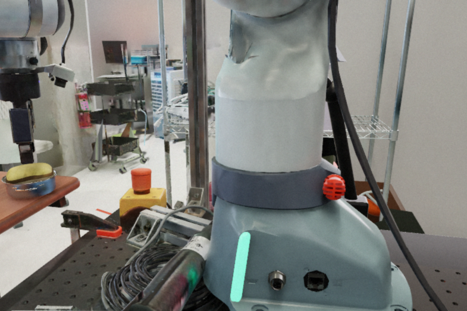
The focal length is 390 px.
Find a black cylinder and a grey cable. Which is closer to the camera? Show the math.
Black cylinder: at (179, 280), depth ≈ 38.7 cm
Grey cable: at (150, 241), depth ≈ 59.1 cm
Compare the depths: 38.7 < 59.1
Closer to the camera: black cylinder
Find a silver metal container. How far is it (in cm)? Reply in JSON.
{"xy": [40, 189], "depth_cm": 73.4}
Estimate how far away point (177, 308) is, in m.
0.361
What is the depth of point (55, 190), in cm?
77.5
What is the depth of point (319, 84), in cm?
35.3
